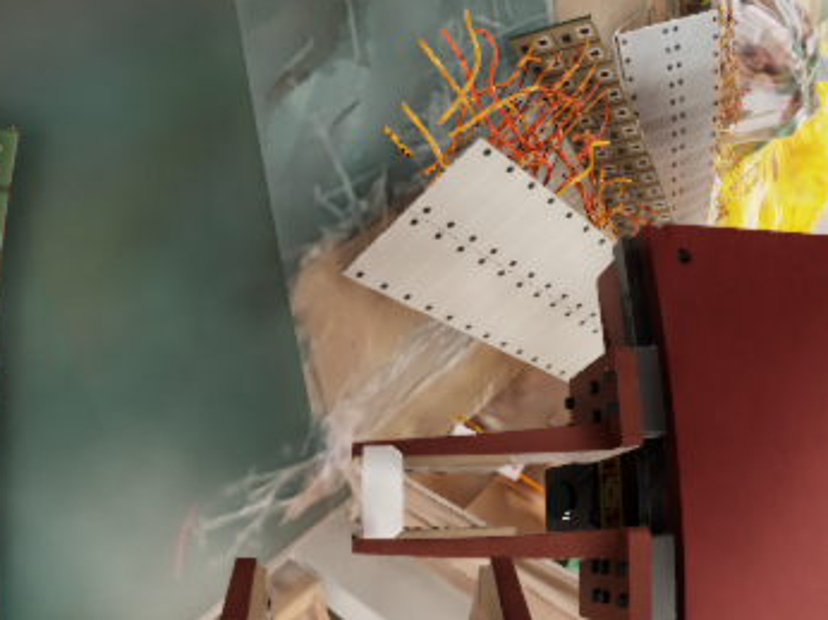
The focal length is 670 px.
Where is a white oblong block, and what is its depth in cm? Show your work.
Location: (388, 477)
Endpoints: (381, 448), (381, 538)
Apparent size = 538 − 448 = 90 px
True size ≈ 1.9 cm
Depth = focal length × true size / apparent size = 670 × 1.9 / 90 = 14.1 cm
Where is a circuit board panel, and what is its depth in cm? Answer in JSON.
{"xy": [539, 333], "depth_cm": 37.0}
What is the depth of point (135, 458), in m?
0.264
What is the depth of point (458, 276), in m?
0.322
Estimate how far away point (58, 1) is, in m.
0.181
